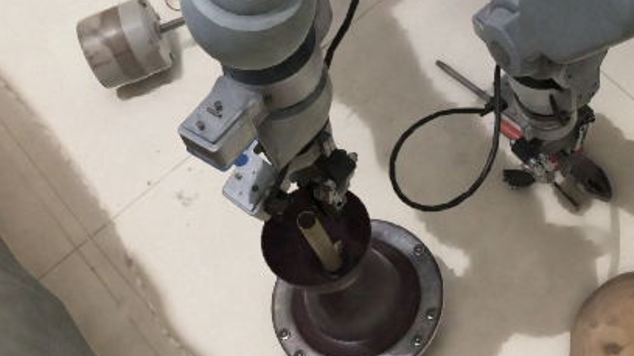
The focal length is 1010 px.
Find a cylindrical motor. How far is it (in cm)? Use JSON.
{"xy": [140, 47], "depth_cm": 127.6}
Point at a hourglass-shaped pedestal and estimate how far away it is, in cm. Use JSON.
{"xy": [409, 247], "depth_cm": 113.3}
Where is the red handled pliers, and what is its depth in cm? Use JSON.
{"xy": [588, 171], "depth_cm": 116.4}
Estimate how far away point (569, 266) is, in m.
1.141
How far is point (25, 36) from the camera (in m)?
1.420
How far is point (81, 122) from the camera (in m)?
1.349
